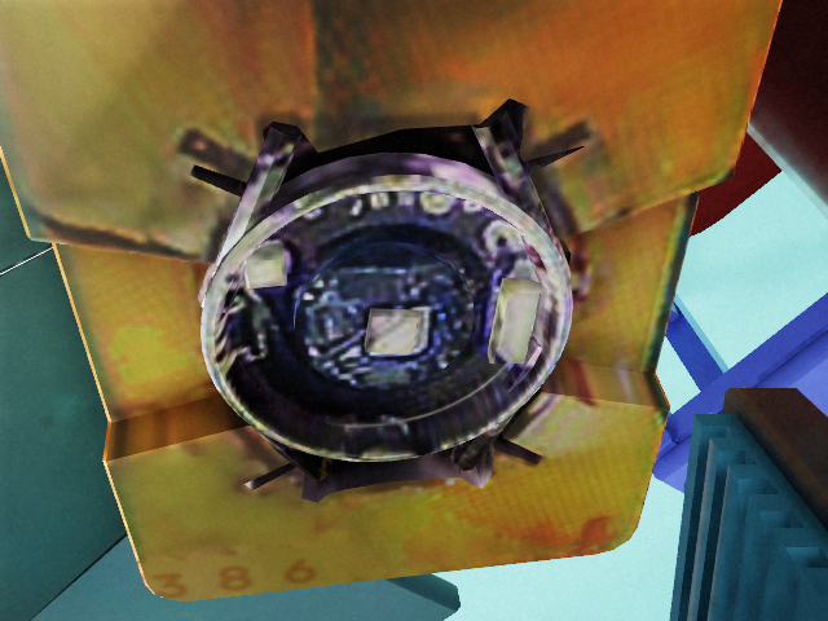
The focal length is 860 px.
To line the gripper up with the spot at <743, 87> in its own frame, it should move 4.0 cm to the right and 3.3 cm up.
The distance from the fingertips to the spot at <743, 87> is 5.7 cm.
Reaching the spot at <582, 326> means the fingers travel 2.9 cm to the right, 0.2 cm up and 4.0 cm forward.
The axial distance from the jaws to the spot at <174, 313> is 3.1 cm.
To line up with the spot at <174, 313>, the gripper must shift left.
